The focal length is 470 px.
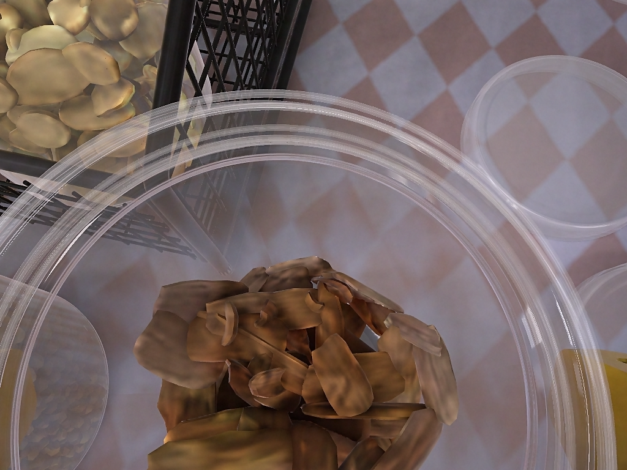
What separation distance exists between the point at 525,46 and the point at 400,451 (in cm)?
20.4

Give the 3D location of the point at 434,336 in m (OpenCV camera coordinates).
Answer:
(0.030, 0.025, 0.116)

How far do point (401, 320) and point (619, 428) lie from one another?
0.07 meters

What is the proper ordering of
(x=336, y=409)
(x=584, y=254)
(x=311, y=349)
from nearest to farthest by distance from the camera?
(x=336, y=409) → (x=311, y=349) → (x=584, y=254)

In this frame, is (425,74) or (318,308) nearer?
(318,308)

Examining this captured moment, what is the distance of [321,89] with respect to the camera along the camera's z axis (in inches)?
8.77

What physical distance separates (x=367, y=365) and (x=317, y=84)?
14.2 centimetres

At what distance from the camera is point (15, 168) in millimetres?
114

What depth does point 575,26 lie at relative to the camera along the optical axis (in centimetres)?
23.3

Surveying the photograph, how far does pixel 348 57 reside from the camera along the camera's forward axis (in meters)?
0.23

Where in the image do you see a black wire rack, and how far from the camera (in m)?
(174, 65), 0.100 m

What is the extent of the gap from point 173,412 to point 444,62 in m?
0.19

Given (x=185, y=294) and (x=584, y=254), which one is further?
(x=584, y=254)

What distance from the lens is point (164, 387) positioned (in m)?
0.14

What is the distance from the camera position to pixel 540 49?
0.23m

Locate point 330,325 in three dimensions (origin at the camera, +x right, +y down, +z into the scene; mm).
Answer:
(5, 26, 133)

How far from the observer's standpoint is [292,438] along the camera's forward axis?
0.13 metres

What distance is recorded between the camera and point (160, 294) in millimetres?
119
